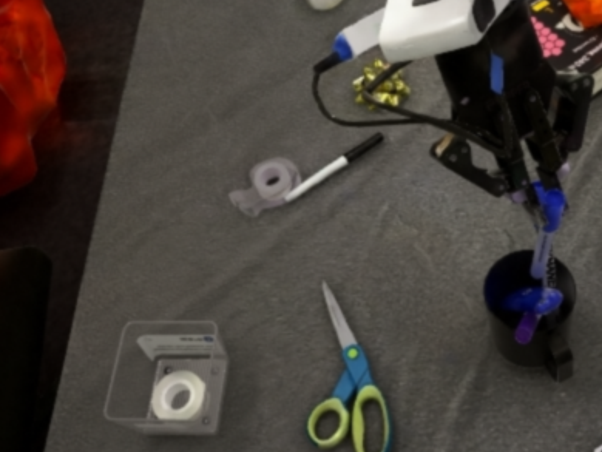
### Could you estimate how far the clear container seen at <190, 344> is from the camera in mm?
925 millimetres.

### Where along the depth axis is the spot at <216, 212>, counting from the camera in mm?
1043 millimetres.

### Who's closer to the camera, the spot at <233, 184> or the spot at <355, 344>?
The spot at <355, 344>.

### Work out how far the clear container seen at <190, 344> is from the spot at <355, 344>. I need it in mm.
170 millimetres.

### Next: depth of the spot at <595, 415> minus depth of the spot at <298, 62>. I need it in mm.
-301 millimetres.

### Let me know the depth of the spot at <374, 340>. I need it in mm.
918 millimetres.

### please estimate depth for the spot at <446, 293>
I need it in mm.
923 millimetres.

